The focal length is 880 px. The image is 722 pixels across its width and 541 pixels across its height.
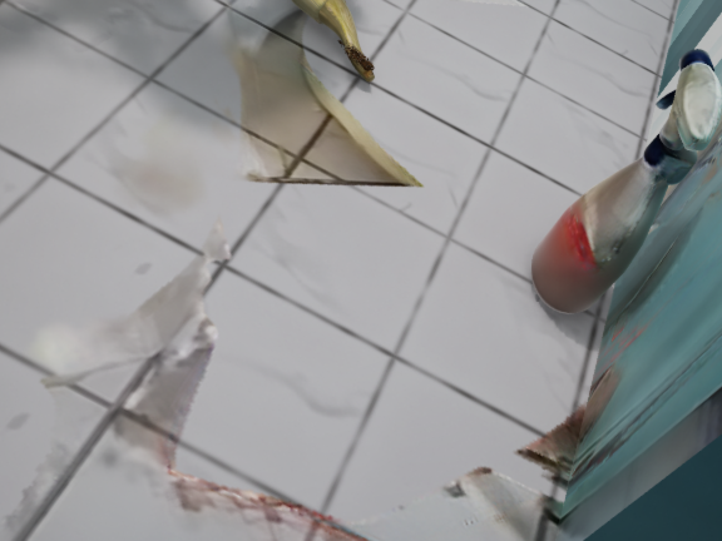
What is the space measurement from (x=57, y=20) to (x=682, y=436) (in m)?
0.629

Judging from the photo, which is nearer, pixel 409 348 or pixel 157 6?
pixel 409 348

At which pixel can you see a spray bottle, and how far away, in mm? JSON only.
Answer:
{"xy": [587, 234], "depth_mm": 705}

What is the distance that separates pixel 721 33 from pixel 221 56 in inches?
20.32

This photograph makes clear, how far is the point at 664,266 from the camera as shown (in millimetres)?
699

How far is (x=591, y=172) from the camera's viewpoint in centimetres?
91.2

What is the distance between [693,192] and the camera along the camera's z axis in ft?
2.379

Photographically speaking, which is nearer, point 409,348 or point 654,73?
point 409,348

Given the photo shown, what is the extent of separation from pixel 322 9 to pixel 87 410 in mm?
495

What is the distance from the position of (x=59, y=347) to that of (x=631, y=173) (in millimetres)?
442

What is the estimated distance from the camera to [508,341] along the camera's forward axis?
727 millimetres

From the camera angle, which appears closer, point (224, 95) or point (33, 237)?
point (33, 237)

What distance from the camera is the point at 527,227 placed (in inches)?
32.46

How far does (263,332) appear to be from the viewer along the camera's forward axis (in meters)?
0.655

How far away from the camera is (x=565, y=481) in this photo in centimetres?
65.8

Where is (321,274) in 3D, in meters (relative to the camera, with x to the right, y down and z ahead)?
(-0.032, 0.004, 0.707)

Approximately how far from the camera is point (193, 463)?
0.573 m

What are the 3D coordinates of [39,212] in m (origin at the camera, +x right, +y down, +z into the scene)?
(-0.238, -0.043, 0.658)
